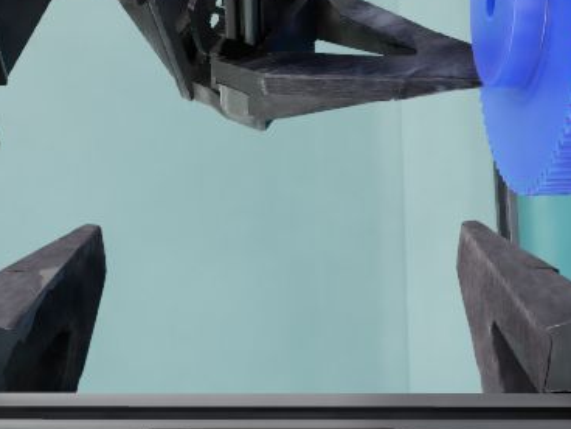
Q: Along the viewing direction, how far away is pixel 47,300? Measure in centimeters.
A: 19.0 centimetres
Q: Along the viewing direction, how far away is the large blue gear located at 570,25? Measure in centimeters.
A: 28.7 centimetres
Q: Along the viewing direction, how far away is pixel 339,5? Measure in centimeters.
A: 37.8 centimetres
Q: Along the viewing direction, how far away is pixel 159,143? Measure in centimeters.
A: 68.4 centimetres
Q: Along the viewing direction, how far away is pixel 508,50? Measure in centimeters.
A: 31.3 centimetres
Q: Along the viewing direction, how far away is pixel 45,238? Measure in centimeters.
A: 66.3 centimetres
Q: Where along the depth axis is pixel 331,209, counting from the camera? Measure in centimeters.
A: 66.8 centimetres
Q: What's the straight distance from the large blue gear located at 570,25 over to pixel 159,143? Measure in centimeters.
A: 42.8 centimetres
